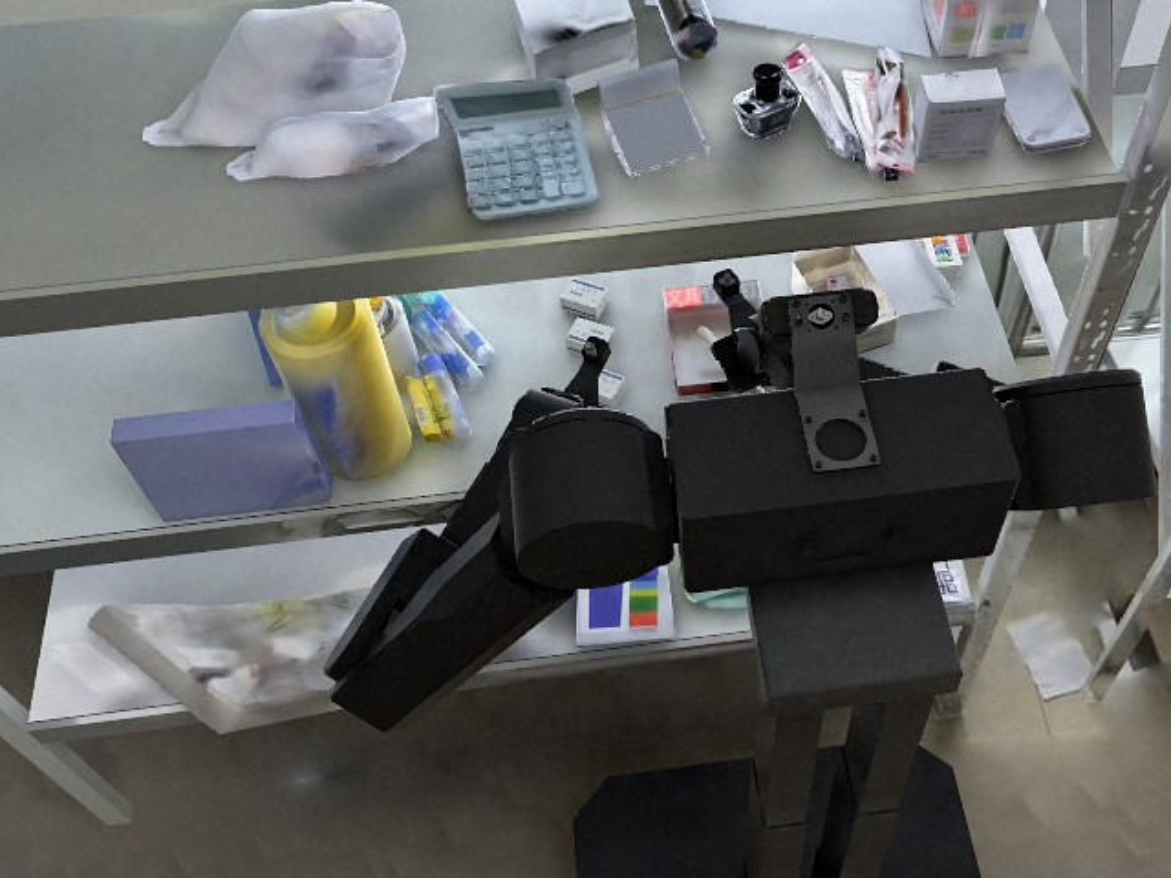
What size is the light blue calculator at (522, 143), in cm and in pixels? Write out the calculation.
Real size: about 12.3 cm
Opposite edges: (461, 159), (583, 129)
Size in the image = sqrt((583 - 461)^2 + (159 - 129)^2) = 126 px
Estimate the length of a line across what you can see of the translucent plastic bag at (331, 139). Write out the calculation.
Real size: about 6.1 cm
Opposite edges: (327, 111), (337, 175)
Size in the image = sqrt((337 - 327)^2 + (175 - 111)^2) = 65 px
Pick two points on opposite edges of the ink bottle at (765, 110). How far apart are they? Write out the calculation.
Real size: about 6.5 cm
Opposite edges: (739, 121), (800, 96)
Size in the image = sqrt((800 - 739)^2 + (121 - 96)^2) = 66 px
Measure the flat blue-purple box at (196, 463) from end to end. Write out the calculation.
Real size: about 20.7 cm
Opposite edges: (130, 472), (318, 449)
Size in the image = sqrt((318 - 130)^2 + (472 - 449)^2) = 189 px
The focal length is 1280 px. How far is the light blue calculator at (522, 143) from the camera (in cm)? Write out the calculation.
Depth = focal length * real size / size in the image = 1280 * 12.3 / 126 = 125.0 cm
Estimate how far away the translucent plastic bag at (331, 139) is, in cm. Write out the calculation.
Depth = focal length * real size / size in the image = 1280 * 6.1 / 65 = 120.1 cm
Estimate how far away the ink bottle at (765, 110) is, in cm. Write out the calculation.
Depth = focal length * real size / size in the image = 1280 * 6.5 / 66 = 126.1 cm
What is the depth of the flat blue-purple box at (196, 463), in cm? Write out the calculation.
Depth = focal length * real size / size in the image = 1280 * 20.7 / 189 = 140.2 cm
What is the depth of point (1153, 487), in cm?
101.9
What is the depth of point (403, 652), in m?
1.155
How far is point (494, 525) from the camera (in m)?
1.072
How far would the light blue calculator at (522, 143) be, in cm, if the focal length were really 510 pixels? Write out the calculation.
Depth = focal length * real size / size in the image = 510 * 12.3 / 126 = 49.8 cm
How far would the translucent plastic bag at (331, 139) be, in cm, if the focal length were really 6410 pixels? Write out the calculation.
Depth = focal length * real size / size in the image = 6410 * 6.1 / 65 = 601.6 cm
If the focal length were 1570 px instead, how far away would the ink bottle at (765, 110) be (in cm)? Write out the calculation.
Depth = focal length * real size / size in the image = 1570 * 6.5 / 66 = 154.6 cm
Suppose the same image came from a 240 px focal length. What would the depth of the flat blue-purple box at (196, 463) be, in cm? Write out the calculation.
Depth = focal length * real size / size in the image = 240 * 20.7 / 189 = 26.3 cm
